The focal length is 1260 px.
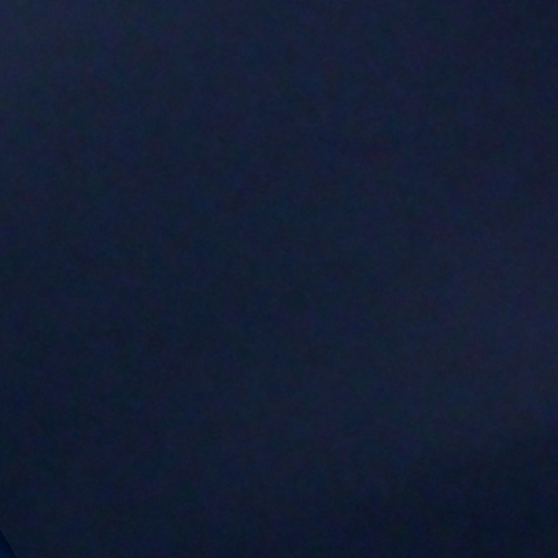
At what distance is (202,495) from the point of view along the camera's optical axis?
0.11m

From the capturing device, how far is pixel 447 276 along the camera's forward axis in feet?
0.35

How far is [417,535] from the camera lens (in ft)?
0.35

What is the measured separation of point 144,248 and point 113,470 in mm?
19

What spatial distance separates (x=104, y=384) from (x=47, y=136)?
0.073 feet

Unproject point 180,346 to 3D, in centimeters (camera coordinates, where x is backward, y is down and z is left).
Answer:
(-10.9, 0.6, 0.8)

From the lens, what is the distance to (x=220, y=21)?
0.11 m

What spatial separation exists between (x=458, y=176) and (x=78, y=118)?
0.03m

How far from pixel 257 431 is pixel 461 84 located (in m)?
0.04

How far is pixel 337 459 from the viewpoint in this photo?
10.7 centimetres

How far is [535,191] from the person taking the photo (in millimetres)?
108

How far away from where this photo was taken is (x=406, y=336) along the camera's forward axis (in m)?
0.11

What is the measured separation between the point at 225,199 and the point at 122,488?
1.03 inches

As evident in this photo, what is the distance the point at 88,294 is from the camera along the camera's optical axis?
10.9cm

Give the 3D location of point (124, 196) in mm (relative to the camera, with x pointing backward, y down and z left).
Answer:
(-110, -7, 13)

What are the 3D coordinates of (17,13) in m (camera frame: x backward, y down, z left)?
(-0.111, -0.024, 0.023)

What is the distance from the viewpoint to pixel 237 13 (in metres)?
0.11
